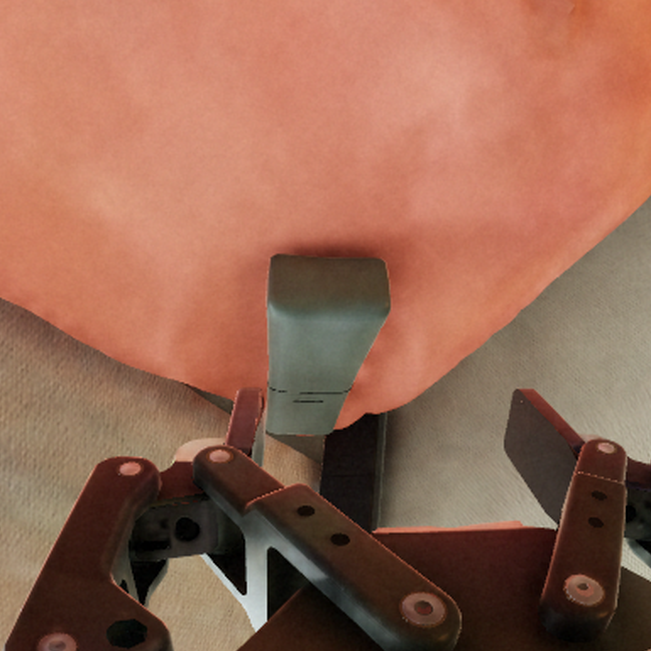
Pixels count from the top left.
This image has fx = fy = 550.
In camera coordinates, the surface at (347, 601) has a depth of 7.2 centimetres.
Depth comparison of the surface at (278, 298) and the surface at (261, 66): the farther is the surface at (278, 298).
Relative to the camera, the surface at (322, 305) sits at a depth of 20.0 centimetres.
